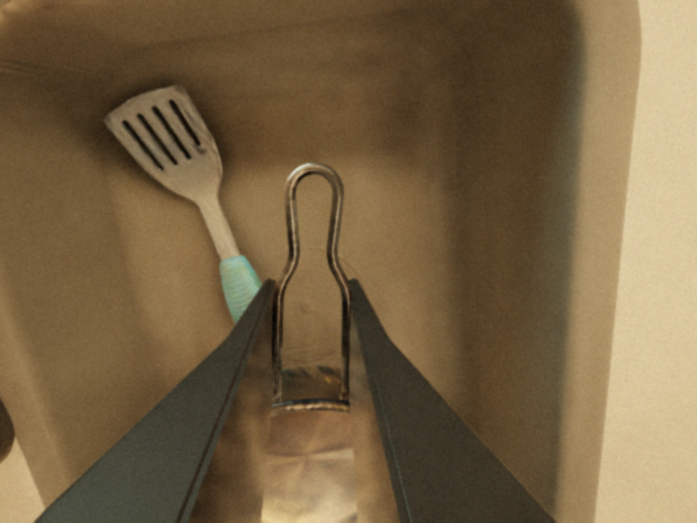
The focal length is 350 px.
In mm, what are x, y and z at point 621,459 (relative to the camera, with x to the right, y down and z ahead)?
(84, 61, 115)

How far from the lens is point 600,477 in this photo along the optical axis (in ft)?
0.382

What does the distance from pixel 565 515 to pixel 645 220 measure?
0.093 m

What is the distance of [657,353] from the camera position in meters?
0.106

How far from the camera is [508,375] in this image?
0.451 ft

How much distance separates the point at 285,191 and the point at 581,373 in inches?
3.72

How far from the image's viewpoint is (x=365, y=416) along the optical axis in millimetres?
71

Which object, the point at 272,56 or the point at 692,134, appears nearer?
the point at 692,134

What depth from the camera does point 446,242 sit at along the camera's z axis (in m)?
0.164

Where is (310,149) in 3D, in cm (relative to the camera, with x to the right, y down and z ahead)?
(-1.7, -5.0, 15.6)

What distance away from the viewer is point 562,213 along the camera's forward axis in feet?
0.313

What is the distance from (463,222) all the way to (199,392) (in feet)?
0.422

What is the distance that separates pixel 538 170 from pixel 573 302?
0.124 ft

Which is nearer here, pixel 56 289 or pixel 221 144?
pixel 56 289

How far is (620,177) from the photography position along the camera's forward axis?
0.293 feet

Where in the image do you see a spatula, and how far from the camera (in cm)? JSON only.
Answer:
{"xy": [198, 183], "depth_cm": 15.3}

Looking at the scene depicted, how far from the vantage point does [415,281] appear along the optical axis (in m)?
0.172

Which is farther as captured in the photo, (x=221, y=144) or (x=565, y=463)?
(x=221, y=144)
